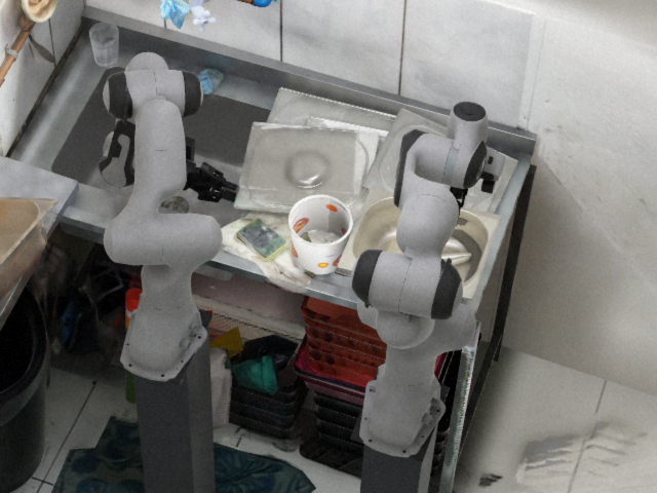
Question: the depth at the clear drinking glass at (110, 35)?
Answer: 4.65 m

Question: From where this photo was taken, how far away is the printed tub at (326, 222)?
Answer: 4.33 m

Question: Checking: how far is the large rectangular lid at (300, 110) from my camera right now?
Answer: 4.55 m

Question: How do pixel (477, 169) and pixel (219, 120) compare, which is closer to the camera?
Answer: pixel (477, 169)

Question: When you look at this photo, can you tell me which of the two, pixel (342, 321) or pixel (285, 324), is positioned farther away from the camera that took it?
Answer: pixel (285, 324)

